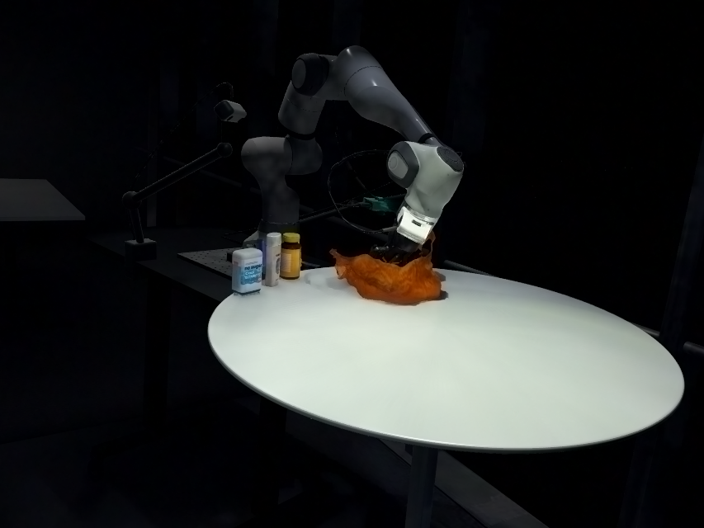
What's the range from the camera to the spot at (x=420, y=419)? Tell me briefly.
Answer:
Looks like 0.85 m.
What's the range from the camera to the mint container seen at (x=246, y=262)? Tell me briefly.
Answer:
Looks like 1.30 m.
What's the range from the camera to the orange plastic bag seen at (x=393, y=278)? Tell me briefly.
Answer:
Looks like 1.31 m.
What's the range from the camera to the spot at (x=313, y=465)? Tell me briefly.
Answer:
Looks like 2.59 m.
